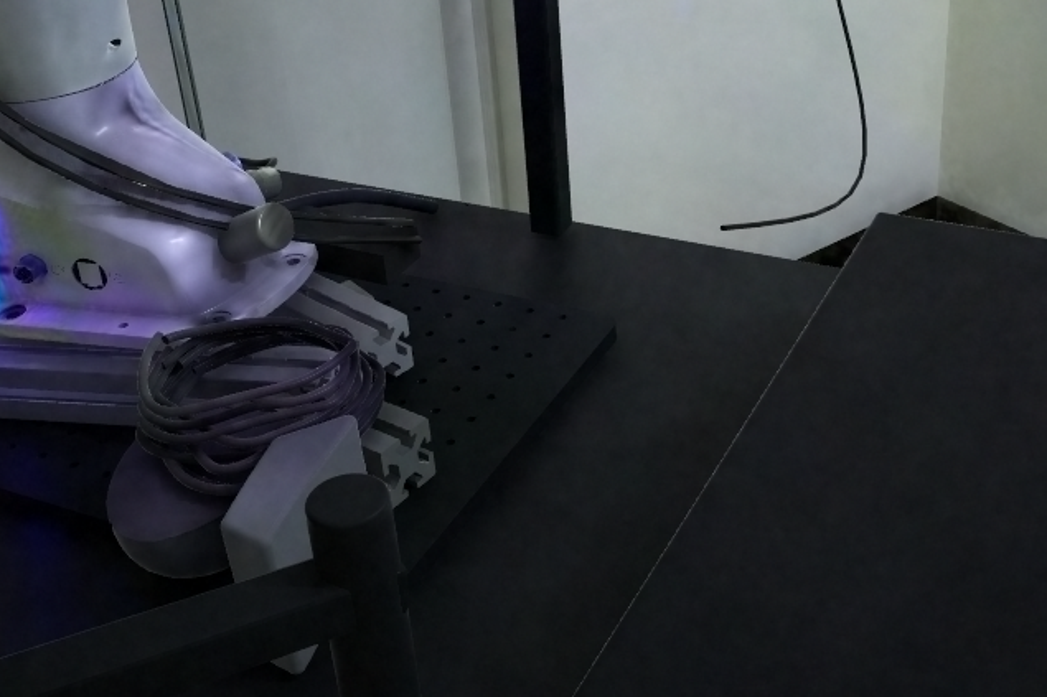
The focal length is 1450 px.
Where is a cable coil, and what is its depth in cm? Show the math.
Location: (170, 388)
Endpoints: (138, 406), (382, 406)
Apparent size = 382 - 138 = 244 px
Real size ≈ 13.0 cm
Depth = focal length · real size / apparent size = 1450 · 13.0 / 244 = 77.3 cm
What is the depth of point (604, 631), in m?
0.748
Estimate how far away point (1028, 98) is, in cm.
232.3
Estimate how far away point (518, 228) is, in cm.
114.4
